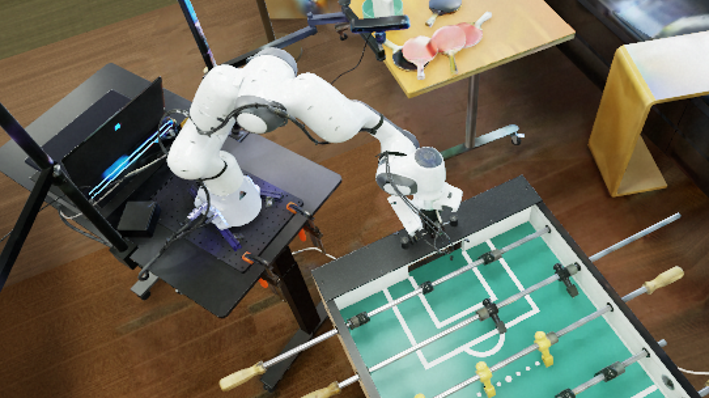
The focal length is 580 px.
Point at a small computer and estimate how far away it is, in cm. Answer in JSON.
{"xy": [143, 214], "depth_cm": 181.4}
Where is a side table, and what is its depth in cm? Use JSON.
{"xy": [691, 55], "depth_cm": 240.6}
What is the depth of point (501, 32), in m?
2.39
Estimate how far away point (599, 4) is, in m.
2.95
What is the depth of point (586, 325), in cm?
166.7
